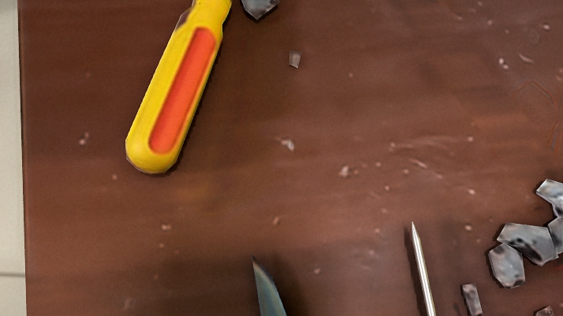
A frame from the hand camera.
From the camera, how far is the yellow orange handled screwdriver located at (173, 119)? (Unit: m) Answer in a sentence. The yellow orange handled screwdriver located at (173, 119) lies at roughly 0.198 m from the camera.
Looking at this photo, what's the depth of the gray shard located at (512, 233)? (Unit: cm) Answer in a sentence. The gray shard located at (512, 233) is at a depth of 21.1 cm.
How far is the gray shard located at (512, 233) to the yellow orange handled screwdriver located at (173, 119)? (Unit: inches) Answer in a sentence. The Euclidean distance from the gray shard located at (512, 233) to the yellow orange handled screwdriver located at (173, 119) measures 8.3 in.
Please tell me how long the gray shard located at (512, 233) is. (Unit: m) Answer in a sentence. Tip to tip, the gray shard located at (512, 233) measures about 0.035 m.
